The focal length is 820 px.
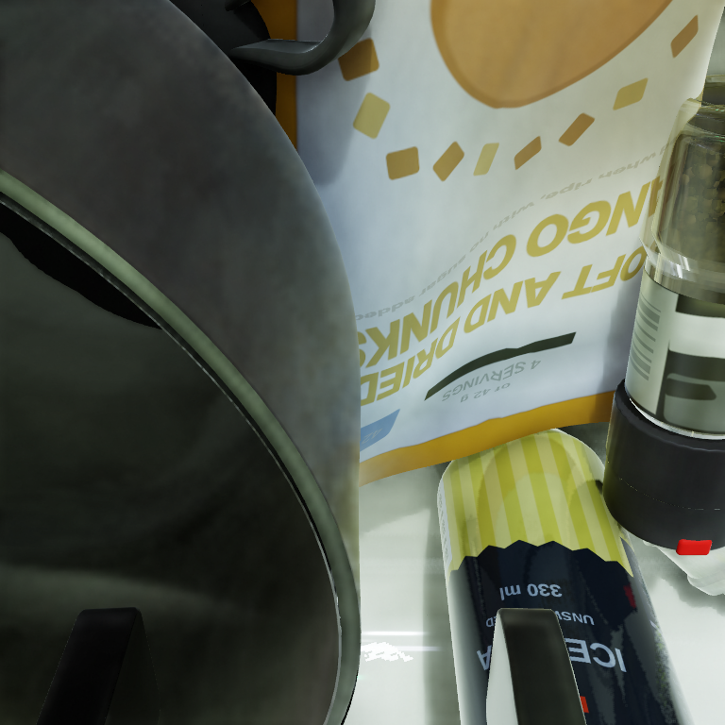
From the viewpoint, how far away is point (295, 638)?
145mm

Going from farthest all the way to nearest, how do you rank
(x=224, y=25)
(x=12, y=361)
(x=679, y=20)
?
(x=12, y=361) → (x=679, y=20) → (x=224, y=25)

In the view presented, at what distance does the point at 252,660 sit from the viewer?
0.16m

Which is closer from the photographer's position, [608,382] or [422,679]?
[608,382]

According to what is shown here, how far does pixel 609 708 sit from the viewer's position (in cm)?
18.2

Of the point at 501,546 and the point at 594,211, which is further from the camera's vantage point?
the point at 501,546

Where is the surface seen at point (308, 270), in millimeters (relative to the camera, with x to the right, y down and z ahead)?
(-7, -13, 112)

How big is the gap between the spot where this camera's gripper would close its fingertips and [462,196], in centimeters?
9.1

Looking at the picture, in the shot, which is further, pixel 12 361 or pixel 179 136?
pixel 12 361

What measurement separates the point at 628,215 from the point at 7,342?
0.14 metres

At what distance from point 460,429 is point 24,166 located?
0.19 metres

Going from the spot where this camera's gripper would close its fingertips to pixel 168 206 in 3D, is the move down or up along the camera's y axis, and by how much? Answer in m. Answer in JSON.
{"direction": "up", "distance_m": 0.053}

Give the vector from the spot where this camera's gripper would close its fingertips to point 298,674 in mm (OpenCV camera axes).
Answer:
(-5, 14, 27)

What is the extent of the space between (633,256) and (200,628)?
0.451ft

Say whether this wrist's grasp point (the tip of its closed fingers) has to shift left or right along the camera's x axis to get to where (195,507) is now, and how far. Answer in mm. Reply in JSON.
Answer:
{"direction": "left", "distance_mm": 35}

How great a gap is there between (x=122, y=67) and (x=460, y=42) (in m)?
0.06

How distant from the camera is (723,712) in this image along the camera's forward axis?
0.29 meters

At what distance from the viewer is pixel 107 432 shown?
7.66 inches

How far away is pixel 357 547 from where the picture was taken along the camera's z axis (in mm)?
107

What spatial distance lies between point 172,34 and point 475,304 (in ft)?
0.37

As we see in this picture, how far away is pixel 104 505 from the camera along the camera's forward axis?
0.679 feet

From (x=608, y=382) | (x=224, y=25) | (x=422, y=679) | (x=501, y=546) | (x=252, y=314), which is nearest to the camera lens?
(x=252, y=314)

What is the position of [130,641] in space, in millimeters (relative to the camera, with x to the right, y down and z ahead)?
(-27, 33, 98)

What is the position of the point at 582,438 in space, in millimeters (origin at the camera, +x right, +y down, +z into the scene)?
(73, 25, 275)

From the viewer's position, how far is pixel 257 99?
0.12 meters

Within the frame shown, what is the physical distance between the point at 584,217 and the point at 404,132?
0.226ft

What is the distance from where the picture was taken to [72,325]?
17.6 centimetres
